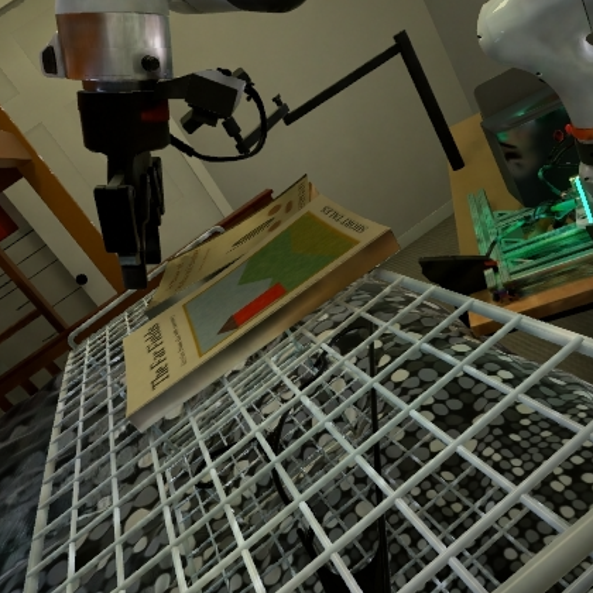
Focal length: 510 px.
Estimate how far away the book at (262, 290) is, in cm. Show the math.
Actual size: about 18.7 cm
Endpoints: (127, 388), (364, 218)
Apparent size = sqrt((364 - 127)^2 + (388 - 218)^2) = 292 px
Depth = focal length * actual size / apparent size = 510 * 18.7 / 292 = 32.7 cm
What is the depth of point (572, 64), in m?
0.683
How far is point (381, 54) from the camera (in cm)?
131.3
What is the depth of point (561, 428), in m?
0.585
